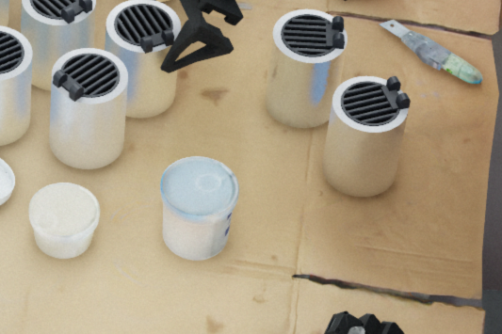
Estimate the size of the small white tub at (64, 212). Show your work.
Real span: about 8.2 cm
Edges: (64, 182), (64, 258)
Span in pixels = 258 - 182 = 76 px
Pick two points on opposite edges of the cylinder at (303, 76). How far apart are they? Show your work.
Real span: about 13.6 cm
Edges: (295, 126), (314, 9)
Span in pixels = sqrt((314 - 295)^2 + (126 - 9)^2) = 119 px
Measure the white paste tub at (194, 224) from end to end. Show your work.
Real span: about 11.2 cm
Edges: (199, 156), (199, 260)
Span in pixels = 260 - 156 = 104 px
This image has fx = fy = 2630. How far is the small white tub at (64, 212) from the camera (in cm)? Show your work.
Depth = focal length * real span / span in pixels = 2630 * 8.2 / 76 = 283.8 cm
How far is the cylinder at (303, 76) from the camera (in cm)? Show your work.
Depth = focal length * real span / span in pixels = 2630 * 13.6 / 119 = 300.6 cm
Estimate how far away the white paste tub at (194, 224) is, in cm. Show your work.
Depth = focal length * real span / span in pixels = 2630 * 11.2 / 104 = 283.2 cm
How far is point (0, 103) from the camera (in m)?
2.882
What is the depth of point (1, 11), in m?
3.021
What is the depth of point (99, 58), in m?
2.884
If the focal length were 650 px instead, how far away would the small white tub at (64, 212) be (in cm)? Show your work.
Depth = focal length * real span / span in pixels = 650 * 8.2 / 76 = 70.1 cm
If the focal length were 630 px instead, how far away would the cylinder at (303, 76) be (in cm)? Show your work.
Depth = focal length * real span / span in pixels = 630 * 13.6 / 119 = 72.0 cm
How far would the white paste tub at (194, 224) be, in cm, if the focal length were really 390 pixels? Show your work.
Depth = focal length * real span / span in pixels = 390 * 11.2 / 104 = 42.0 cm
